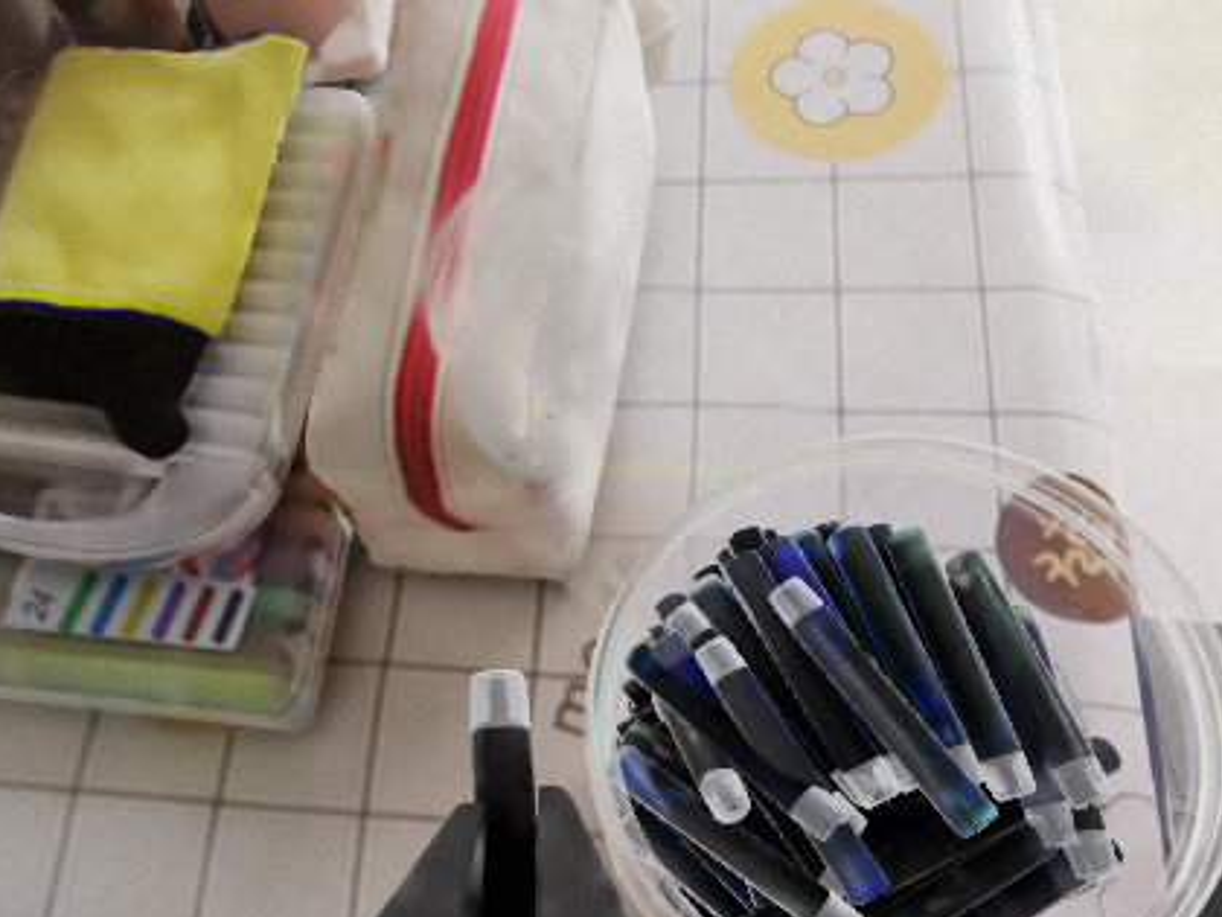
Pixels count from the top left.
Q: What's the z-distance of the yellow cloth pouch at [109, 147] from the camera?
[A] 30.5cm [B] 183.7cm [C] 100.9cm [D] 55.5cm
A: A
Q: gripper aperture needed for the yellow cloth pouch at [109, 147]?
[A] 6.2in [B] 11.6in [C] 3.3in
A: C
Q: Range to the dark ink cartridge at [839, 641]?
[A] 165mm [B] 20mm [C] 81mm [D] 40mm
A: A
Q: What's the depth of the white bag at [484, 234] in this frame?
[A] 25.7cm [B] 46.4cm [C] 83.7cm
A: A
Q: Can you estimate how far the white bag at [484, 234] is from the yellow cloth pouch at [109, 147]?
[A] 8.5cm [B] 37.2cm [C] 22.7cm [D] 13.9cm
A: D
